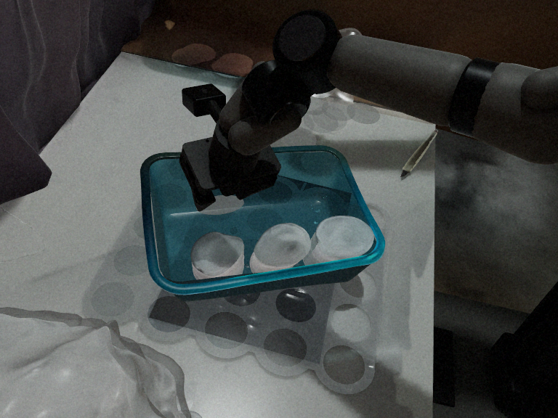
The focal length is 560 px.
the clear disc @ column 361, row 109 depth (from camera):
1019 millimeters
further back: the translucent plastic sheet @ column 244, row 326 or the spot at pixel column 362, row 63:
The translucent plastic sheet @ column 244, row 326
the translucent disc @ column 339, row 119 depth (from camera):
972 millimeters
camera proximity the spot at pixel column 378, row 49 vs the spot at pixel column 437, row 277:
The spot at pixel column 378, row 49
